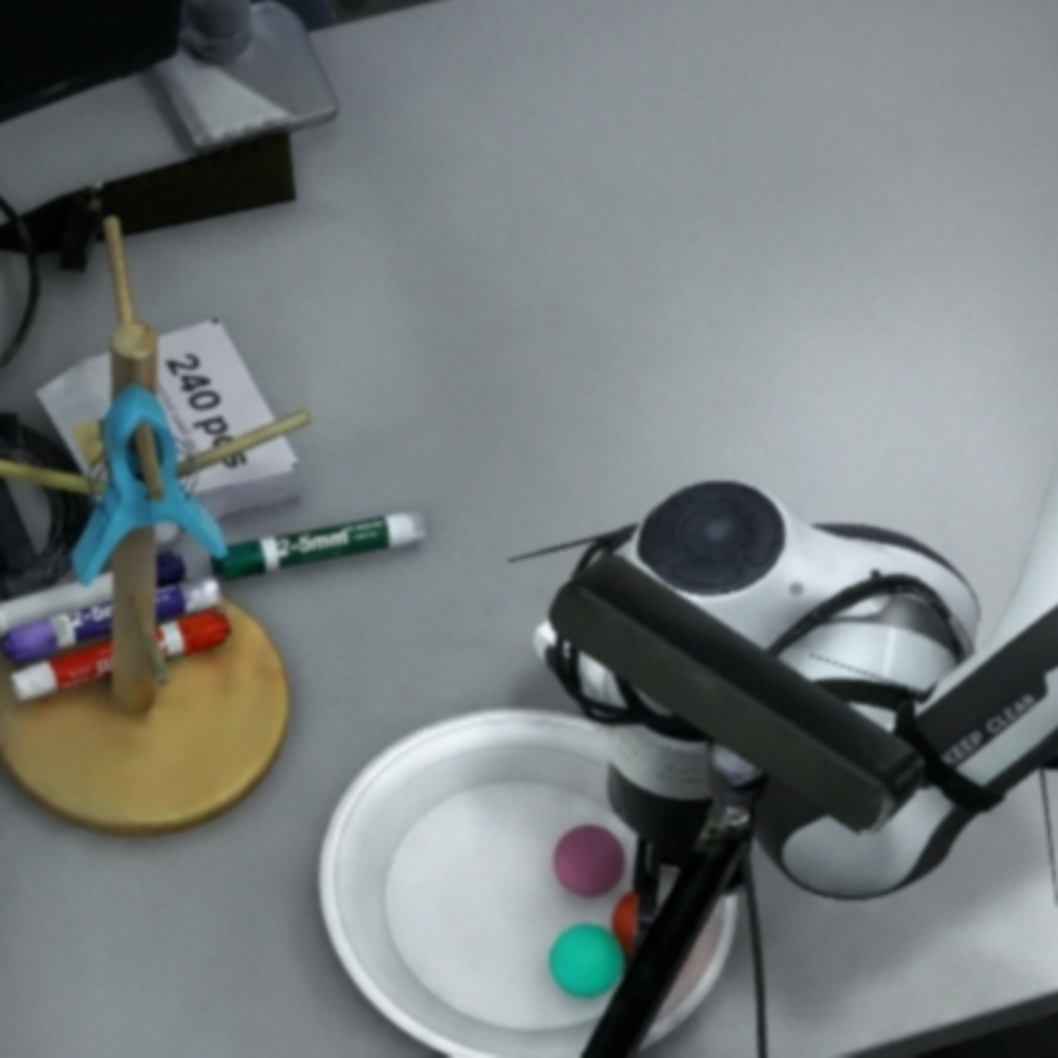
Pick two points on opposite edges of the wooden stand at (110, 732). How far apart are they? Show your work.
Actual size ≈ 16.8 cm
Edges: (32, 803), (245, 611)
Apparent size = √((245 − 32)² + (803 − 611)²) = 287 px
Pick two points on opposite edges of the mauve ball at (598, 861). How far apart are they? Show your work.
Actual size ≈ 4.0 cm
Edges: (552, 861), (626, 861)
Apparent size = 626 − 552 = 74 px
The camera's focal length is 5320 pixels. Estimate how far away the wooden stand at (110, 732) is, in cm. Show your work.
Distance from the camera = focal length × actual size / apparent size = 5320 × 16.8 / 287 = 311.4 cm
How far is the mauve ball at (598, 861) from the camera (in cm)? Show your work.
Distance from the camera = focal length × actual size / apparent size = 5320 × 4.0 / 74 = 287.6 cm
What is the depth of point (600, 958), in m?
2.841
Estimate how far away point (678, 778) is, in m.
2.667
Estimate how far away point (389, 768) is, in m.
2.917
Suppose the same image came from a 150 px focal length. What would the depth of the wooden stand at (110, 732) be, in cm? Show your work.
Distance from the camera = focal length × actual size / apparent size = 150 × 16.8 / 287 = 8.8 cm
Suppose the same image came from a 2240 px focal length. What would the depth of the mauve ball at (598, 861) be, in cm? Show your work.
Distance from the camera = focal length × actual size / apparent size = 2240 × 4.0 / 74 = 121.1 cm
